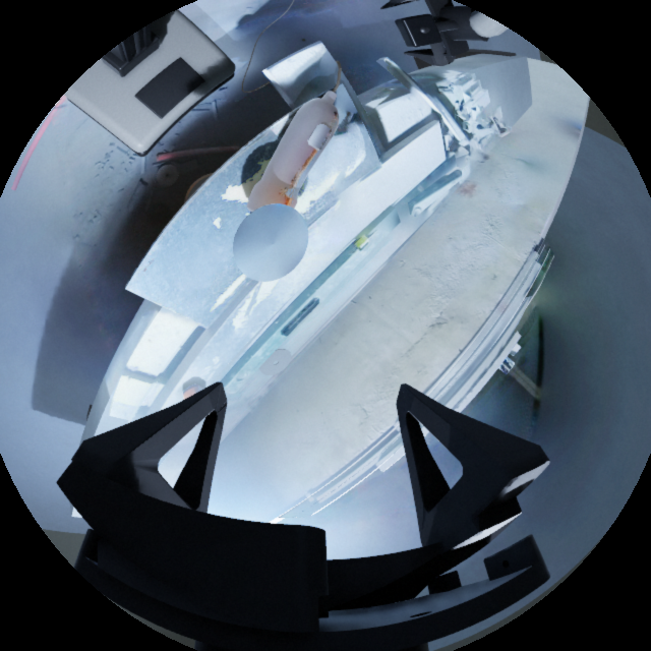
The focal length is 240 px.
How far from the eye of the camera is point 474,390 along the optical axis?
0.470 metres

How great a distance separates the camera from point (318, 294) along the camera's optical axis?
0.547 m

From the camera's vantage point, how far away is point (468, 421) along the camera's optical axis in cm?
6.7

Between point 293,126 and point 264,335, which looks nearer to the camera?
point 293,126

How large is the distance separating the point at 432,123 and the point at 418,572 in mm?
757

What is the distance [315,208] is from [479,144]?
77.5 centimetres

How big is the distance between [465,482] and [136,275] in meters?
0.443

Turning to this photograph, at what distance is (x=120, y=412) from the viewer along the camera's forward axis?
16.46 inches

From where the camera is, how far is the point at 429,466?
0.087 metres

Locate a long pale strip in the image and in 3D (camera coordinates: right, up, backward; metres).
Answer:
[234,320], at (-0.190, 0.010, -0.477)

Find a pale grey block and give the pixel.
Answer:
(310, 63)

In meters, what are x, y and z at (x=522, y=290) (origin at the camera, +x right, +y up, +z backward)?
(0.525, 0.094, -0.488)

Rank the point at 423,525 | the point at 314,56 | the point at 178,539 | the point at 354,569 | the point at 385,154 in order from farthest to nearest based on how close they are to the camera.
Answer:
the point at 385,154 > the point at 314,56 > the point at 423,525 > the point at 354,569 > the point at 178,539

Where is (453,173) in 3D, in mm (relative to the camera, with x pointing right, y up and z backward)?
(385, 459, -554)

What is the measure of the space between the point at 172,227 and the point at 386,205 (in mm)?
465

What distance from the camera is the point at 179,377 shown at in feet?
1.536

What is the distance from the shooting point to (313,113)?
9.77 inches

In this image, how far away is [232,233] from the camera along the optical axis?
1.197 ft

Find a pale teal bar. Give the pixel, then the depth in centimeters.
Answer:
[258,356], 55.3 centimeters

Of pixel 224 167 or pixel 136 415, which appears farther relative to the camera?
pixel 136 415
